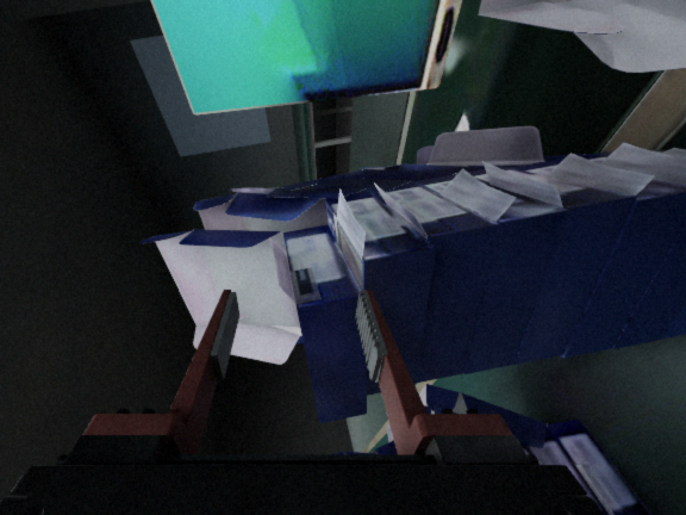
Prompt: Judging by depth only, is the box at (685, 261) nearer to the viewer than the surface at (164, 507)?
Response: Nope

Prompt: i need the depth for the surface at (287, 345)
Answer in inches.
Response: 12.1 in

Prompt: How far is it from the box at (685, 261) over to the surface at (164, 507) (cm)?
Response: 32.3 cm

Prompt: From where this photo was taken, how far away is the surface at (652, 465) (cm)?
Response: 34.4 cm

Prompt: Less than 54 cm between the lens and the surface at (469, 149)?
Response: Yep

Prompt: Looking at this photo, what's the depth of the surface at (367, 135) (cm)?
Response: 93.8 cm

